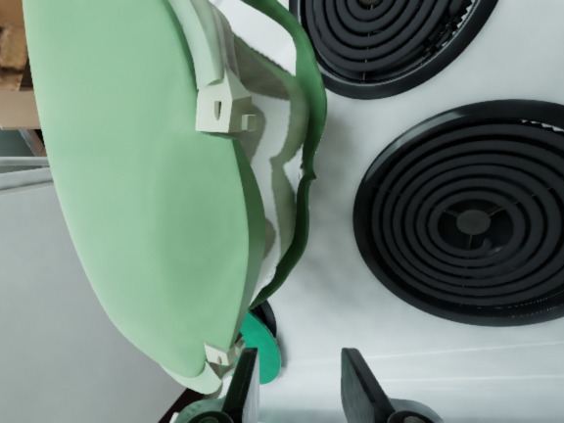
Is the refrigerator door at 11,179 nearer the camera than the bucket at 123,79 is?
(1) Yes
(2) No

2

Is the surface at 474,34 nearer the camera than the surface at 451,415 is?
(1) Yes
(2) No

1

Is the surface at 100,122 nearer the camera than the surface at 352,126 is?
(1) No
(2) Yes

2

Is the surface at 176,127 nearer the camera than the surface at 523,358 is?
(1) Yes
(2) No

1

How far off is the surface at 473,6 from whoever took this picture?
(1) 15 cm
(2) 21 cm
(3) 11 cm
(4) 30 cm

2

